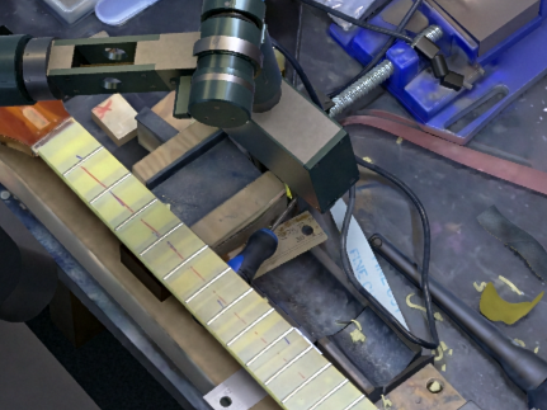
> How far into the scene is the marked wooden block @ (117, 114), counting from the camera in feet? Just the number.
7.2
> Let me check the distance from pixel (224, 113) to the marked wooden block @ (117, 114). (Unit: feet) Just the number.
1.1
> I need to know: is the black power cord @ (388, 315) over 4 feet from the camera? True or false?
True.
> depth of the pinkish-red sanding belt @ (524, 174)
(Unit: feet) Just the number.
7.2
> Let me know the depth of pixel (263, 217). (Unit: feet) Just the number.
6.9
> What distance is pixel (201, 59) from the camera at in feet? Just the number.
6.2
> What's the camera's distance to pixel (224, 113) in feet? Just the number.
6.2
